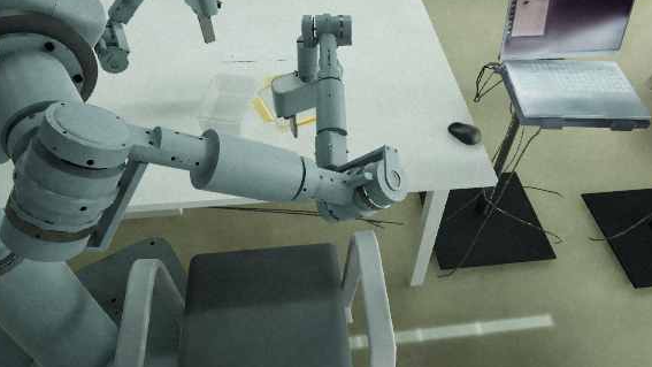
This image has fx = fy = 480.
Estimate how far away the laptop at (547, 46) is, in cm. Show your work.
Actual span ≈ 35.3 cm
Endpoints: (501, 48), (621, 44)
Span in the image = √((621 − 501)² + (48 − 44)²) = 120 px
Distance = focal length × actual span ÷ span in the image = 480 × 35.3 ÷ 120 = 141.2 cm
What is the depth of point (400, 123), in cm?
138.6
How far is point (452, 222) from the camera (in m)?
2.015
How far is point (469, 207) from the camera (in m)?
2.074
